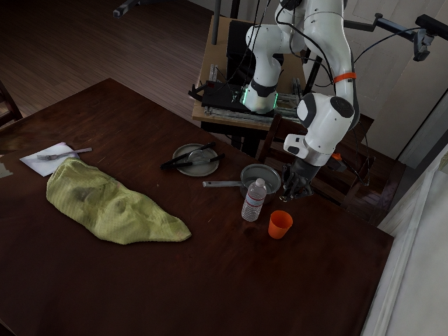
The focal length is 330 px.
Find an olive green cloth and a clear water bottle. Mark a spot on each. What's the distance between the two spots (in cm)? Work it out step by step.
Olive green cloth: pixel (89, 201), depth: about 111.0 cm
Clear water bottle: pixel (254, 210), depth: about 112.9 cm
Offset across the image: about 56.4 cm
Depth offset = 112.9 - 111.0 = 1.9 cm
Total distance = sqrt(offset across the image^2 + depth offset^2) = sqrt(56.4^2 + 1.9^2) = 56.4 cm
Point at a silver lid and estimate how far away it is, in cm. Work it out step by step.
Pixel: (205, 169)
Edges: (183, 173), (217, 167)
Size in pixels = sqrt((217 - 183)^2 + (173 - 167)^2) = 35 px
Actual size: about 14.5 cm
Distance = focal length * actual size / size in pixels = 330 * 14.5 / 35 = 136.7 cm
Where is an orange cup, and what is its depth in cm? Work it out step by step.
Pixel: (276, 227)
Edges: (269, 234), (287, 212)
Size in pixels = sqrt((287 - 269)^2 + (234 - 212)^2) = 28 px
Actual size: about 9.8 cm
Distance = focal length * actual size / size in pixels = 330 * 9.8 / 28 = 115.5 cm
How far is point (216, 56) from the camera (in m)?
1.958
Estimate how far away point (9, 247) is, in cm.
100.0
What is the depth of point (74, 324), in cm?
87.7
